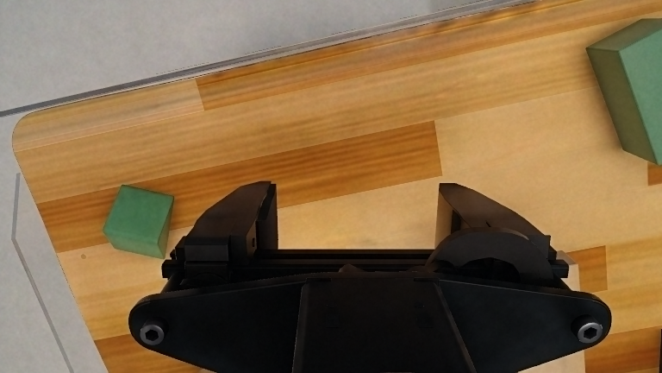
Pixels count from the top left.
### Which has the larger depth value, the spot at (x=296, y=267) or the spot at (x=160, y=285)?
The spot at (x=160, y=285) is deeper.

### Where along the depth axis is the green triangular block seen at (x=141, y=210), counting from the camera?
About 256 mm.

### How far off is the spot at (x=294, y=77) from the green triangular block seen at (x=141, y=210)?
Just about 107 mm.

### In this picture, how far from the camera is the spot at (x=294, y=77)?
Roughly 244 mm.

### Can you tell me which is farther away, the spot at (x=659, y=159) or the spot at (x=118, y=242)?
The spot at (x=118, y=242), it's more distant.

### the depth at the spot at (x=196, y=209)?
About 266 mm.

### What is the direct line distance between the spot at (x=118, y=242) and the spot at (x=160, y=285)?
I'd say 38 mm.

